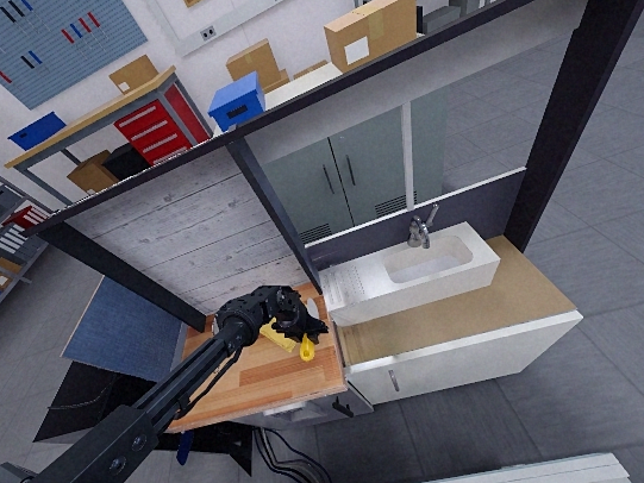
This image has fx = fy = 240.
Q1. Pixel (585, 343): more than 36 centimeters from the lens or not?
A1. yes

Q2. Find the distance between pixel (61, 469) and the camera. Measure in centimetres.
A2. 11.9 centimeters

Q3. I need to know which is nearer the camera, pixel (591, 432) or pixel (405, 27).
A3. pixel (591, 432)

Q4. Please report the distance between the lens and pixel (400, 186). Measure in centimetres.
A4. 116.5 centimeters

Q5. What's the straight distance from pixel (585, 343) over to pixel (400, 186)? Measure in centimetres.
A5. 80.3 centimeters

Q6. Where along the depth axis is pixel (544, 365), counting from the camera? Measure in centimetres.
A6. 80.8 centimeters

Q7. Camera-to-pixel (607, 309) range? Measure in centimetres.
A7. 86.3 centimeters

